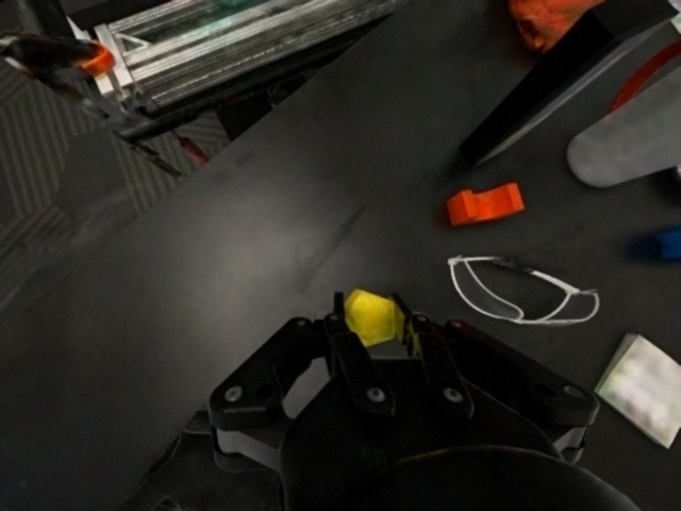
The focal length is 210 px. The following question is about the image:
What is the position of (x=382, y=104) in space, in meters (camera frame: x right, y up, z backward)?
(0.051, 0.183, -0.251)

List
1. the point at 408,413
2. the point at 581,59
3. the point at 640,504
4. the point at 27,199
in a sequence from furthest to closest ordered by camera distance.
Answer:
the point at 27,199 → the point at 640,504 → the point at 581,59 → the point at 408,413

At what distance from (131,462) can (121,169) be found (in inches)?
58.15

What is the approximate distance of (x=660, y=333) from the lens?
231mm

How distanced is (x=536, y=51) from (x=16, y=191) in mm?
2072

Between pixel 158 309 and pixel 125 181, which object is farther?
pixel 125 181

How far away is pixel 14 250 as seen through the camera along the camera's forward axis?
40.00 inches

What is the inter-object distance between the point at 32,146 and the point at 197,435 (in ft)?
6.279

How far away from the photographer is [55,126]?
111.7 cm

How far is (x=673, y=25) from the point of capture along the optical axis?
0.295 metres

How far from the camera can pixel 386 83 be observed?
256 mm

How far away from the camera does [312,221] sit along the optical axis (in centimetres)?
22.6

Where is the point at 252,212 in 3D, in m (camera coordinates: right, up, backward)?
(-0.095, 0.047, -0.224)

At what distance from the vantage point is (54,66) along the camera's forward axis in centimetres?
21.4

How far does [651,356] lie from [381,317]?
308 millimetres

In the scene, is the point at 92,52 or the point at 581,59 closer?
the point at 581,59

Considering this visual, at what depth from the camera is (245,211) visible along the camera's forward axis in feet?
0.734
